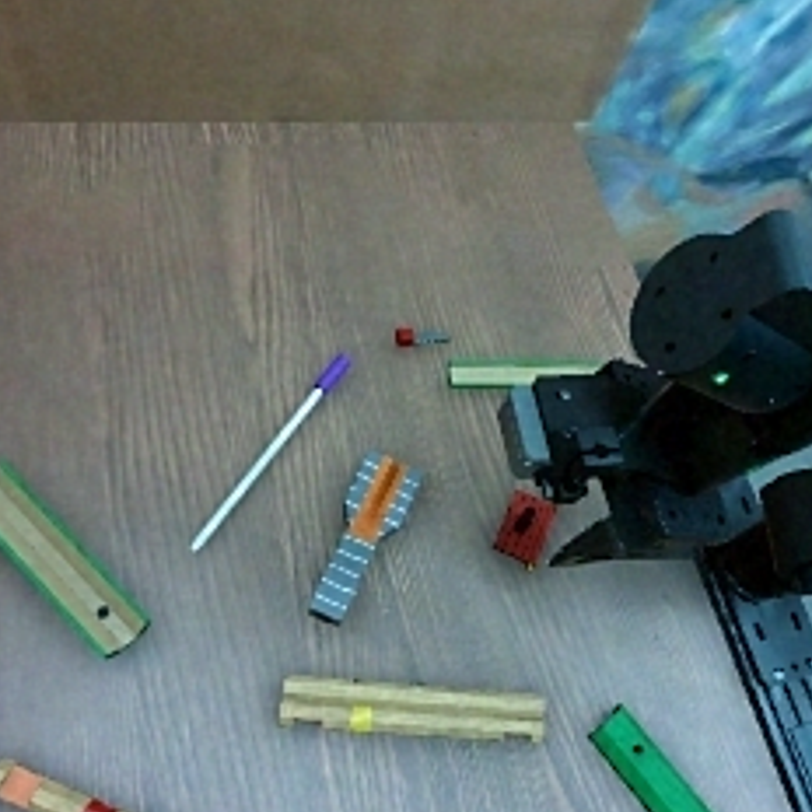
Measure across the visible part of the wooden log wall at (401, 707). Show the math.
Physical size: about 19.5 cm
Opposite edges: (280, 700), (541, 717)
Size in the image = sqrt((541 - 280)^2 + (717 - 700)^2) = 262 px
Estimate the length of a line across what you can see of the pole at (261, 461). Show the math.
Physical size: about 20.9 cm
Opposite edges: (192, 548), (345, 357)
Size in the image = sqrt((345 - 192)^2 + (548 - 357)^2) = 245 px
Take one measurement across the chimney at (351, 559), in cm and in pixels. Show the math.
Physical size: about 14.2 cm
Opposite edges: (324, 622), (393, 465)
Size in the image = sqrt((393 - 324)^2 + (622 - 465)^2) = 171 px
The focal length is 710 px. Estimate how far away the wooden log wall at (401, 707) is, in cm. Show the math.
Depth = focal length * physical size / size in the image = 710 * 19.5 / 262 = 52.8 cm
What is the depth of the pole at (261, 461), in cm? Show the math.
Depth = focal length * physical size / size in the image = 710 * 20.9 / 245 = 60.6 cm
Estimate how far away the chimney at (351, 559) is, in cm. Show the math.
Depth = focal length * physical size / size in the image = 710 * 14.2 / 171 = 59.0 cm
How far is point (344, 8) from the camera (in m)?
0.655
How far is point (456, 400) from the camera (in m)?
0.662
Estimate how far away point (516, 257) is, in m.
0.751
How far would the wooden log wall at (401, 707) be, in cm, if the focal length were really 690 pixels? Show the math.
Depth = focal length * physical size / size in the image = 690 * 19.5 / 262 = 51.4 cm
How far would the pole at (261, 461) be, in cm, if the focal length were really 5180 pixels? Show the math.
Depth = focal length * physical size / size in the image = 5180 * 20.9 / 245 = 441.9 cm
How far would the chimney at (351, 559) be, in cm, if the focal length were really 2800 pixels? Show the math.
Depth = focal length * physical size / size in the image = 2800 * 14.2 / 171 = 232.5 cm
